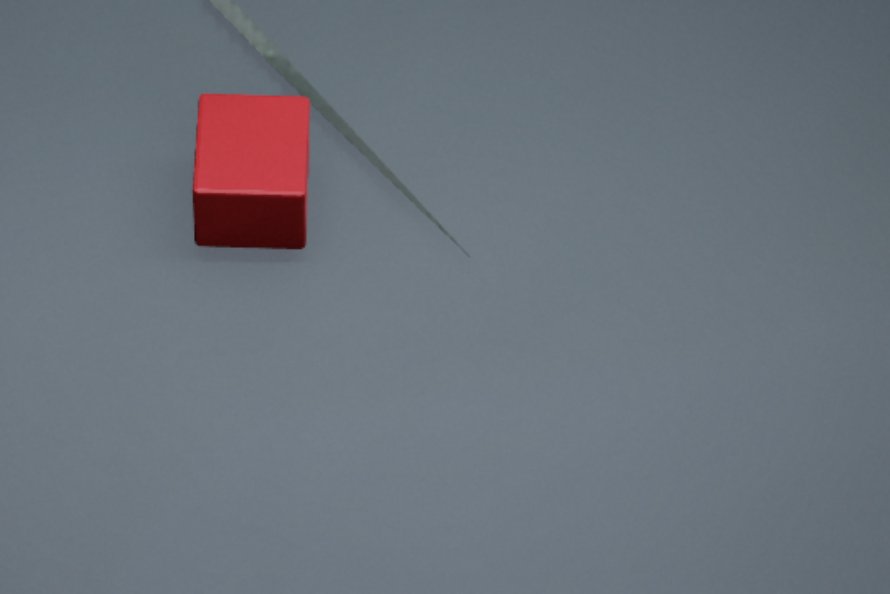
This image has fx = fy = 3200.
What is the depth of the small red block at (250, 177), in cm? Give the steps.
Real size ~ 3.2 cm
Edge pixels: (249, 247), (253, 96)
Size in the image = sqrt((253 - 249)**2 + (247 - 96)**2) = 151 px
Distance from the camera = focal length * real size / size in the image = 3200 * 3.2 / 151 = 67.8 cm
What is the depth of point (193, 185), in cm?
67.3
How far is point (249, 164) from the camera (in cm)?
67.6
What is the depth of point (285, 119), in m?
0.683
